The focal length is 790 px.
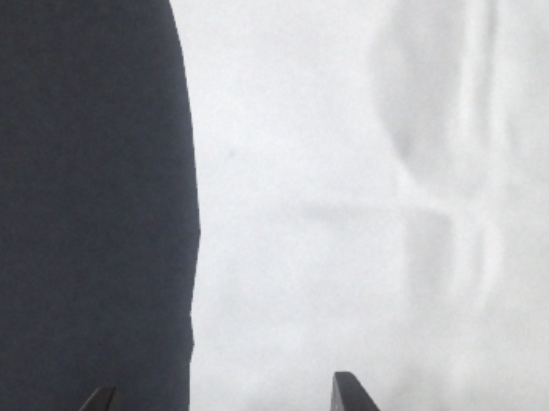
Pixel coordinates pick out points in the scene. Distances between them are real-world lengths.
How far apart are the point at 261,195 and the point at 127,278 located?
0.03 metres

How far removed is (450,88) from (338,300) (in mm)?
45

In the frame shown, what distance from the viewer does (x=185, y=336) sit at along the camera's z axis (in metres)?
0.15

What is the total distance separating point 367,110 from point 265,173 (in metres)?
0.02

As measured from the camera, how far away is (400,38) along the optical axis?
0.15 m

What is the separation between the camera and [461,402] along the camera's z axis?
0.15m

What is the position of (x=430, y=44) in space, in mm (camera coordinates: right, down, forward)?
(28, -29, 147)

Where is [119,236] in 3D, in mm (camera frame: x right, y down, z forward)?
(-30, 6, 151)

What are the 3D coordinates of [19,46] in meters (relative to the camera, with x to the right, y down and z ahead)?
(-0.047, -0.029, 0.146)

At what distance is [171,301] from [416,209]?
0.165ft

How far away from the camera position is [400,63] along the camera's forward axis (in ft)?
0.48

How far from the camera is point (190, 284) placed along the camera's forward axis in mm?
152

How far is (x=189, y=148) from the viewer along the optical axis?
0.490ft

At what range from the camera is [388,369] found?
0.15 meters

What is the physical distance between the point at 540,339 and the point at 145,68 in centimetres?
9.2

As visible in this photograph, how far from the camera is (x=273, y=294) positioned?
0.495ft

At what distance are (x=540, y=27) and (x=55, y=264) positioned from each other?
0.10m

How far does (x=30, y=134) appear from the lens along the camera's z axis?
148 mm
